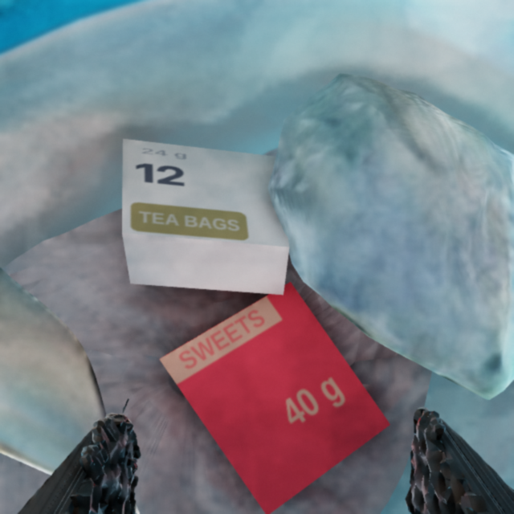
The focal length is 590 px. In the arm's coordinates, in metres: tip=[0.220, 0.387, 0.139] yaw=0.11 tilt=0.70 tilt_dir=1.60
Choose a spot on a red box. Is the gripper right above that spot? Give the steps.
Red box: pixel (300, 422)
Spot straight below the gripper: (245, 382)
Error right in the picture ≈ 0.020 m
Error up in the picture ≈ -0.014 m
Picture right, in the arm's axes = (cos(yaw), sin(yaw)) = (cos(0.11), sin(0.11)) = (0.994, 0.110)
Picture up, in the arm's axes = (-sin(yaw), cos(yaw)) = (-0.110, 0.994)
Move = error right × picture right + error up × picture up = 0.020 × (0.994, 0.110) + (-0.014) × (-0.110, 0.994) = (0.021, -0.012) m
Target = tip + move = (0.220, 0.387) + (0.021, -0.012) = (0.241, 0.375) m
Length of the move = √(0.021² + (-0.012)²) = 0.024 m
Lined up (within 0.02 m)? 0.024 ≥ 0.02, so no
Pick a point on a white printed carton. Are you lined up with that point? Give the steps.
White printed carton: pixel (237, 234)
Spot straight below the gripper: (245, 382)
Error right in the picture ≈ -0.003 m
Error up in the picture ≈ 0.048 m
Picture right, in the arm's axes = (cos(yaw), sin(yaw)) = (cos(0.11), sin(0.11)) = (0.994, 0.110)
Picture up, in the arm's axes = (-sin(yaw), cos(yaw)) = (-0.110, 0.994)
Move = error right × picture right + error up × picture up = -0.003 × (0.994, 0.110) + 0.048 × (-0.110, 0.994) = (-0.008, 0.047) m
Target = tip + move = (0.220, 0.387) + (-0.008, 0.047) = (0.212, 0.434) m
Length of the move = √((-0.008)² + 0.047²) = 0.048 m
Lined up (within 0.02 m)? 0.048 ≥ 0.02, so no
